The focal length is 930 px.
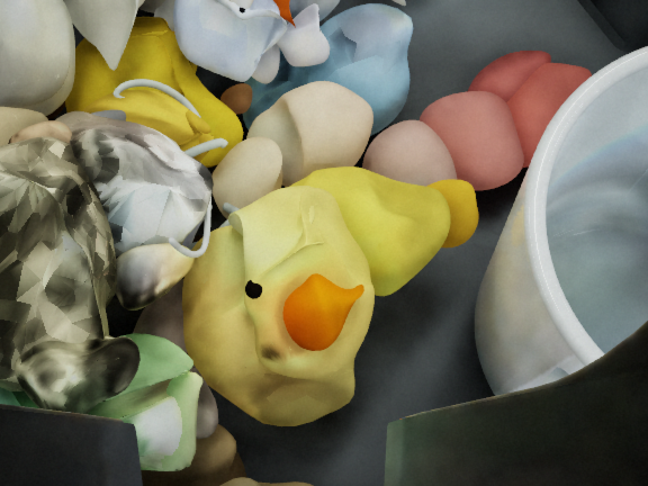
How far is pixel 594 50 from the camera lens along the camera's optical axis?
0.279 meters

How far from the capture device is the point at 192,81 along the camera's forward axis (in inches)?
9.34

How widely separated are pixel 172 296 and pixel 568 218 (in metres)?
0.110

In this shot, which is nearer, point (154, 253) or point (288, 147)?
point (154, 253)

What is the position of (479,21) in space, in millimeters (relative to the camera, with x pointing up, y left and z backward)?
(67, -47, -282)

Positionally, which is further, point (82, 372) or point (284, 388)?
point (284, 388)

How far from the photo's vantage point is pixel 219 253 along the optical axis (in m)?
0.205

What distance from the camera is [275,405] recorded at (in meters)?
0.209

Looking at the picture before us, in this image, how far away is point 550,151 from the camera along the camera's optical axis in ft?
0.566

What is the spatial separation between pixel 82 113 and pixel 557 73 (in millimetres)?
125

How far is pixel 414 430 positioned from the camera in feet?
0.260

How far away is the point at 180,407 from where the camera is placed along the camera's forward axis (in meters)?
0.194

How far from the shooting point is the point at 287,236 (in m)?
0.184

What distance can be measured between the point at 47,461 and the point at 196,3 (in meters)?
0.169

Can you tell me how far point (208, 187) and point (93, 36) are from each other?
6.3 cm

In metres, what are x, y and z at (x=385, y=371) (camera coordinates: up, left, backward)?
(-0.034, -0.016, -0.248)

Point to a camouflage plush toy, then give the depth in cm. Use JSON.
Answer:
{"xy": [61, 212], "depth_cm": 17.5}

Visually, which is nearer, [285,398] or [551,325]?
[551,325]
